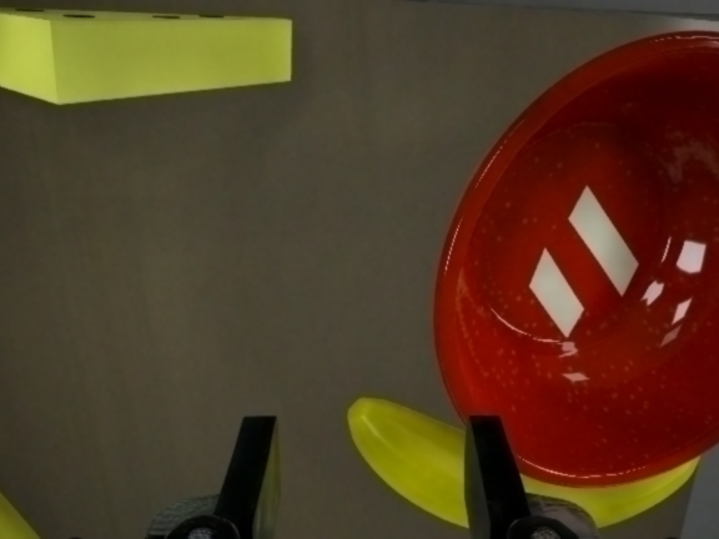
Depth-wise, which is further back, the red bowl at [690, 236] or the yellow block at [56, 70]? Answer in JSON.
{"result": "red bowl"}
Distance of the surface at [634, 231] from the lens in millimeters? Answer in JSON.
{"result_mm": 304}
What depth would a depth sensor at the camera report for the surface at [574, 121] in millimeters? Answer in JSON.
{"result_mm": 276}
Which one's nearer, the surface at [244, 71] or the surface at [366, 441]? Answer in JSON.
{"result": "surface at [244, 71]"}
